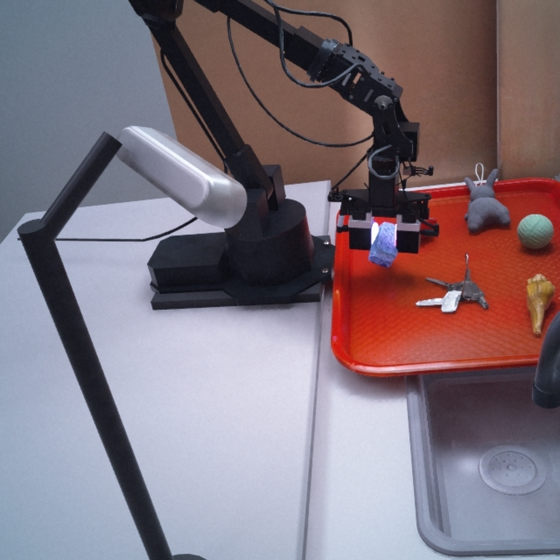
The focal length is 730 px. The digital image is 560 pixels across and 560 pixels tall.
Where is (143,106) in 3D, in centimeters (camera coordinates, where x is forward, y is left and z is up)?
(239.9, 44.9, 57.3)

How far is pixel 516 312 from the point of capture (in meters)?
0.78

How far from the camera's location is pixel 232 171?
0.84m

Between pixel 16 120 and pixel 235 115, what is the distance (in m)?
1.63

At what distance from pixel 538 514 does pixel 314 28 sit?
0.69m

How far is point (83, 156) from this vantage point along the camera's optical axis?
2.52 m

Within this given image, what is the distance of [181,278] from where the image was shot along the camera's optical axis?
902mm

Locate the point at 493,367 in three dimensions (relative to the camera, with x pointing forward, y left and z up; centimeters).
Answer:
(69.0, -20.3, -8.3)

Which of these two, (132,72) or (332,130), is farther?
(132,72)

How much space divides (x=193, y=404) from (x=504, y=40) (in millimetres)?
613

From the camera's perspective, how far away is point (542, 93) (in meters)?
0.97

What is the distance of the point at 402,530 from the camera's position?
0.58 meters

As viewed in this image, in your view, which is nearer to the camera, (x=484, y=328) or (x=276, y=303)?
(x=484, y=328)

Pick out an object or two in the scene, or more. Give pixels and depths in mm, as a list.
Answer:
- gray plush bunny [482,199]: 941 mm
- silver metallic trinket [473,292]: 816 mm
- green textured ball [535,228]: 856 mm
- yellow brown seashell [537,284]: 767 mm
- blue sponge [382,248]: 829 mm

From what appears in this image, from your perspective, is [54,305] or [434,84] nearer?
[54,305]

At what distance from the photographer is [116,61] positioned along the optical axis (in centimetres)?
232.6

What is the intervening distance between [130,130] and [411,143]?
0.43 m

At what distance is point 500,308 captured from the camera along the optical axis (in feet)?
2.59
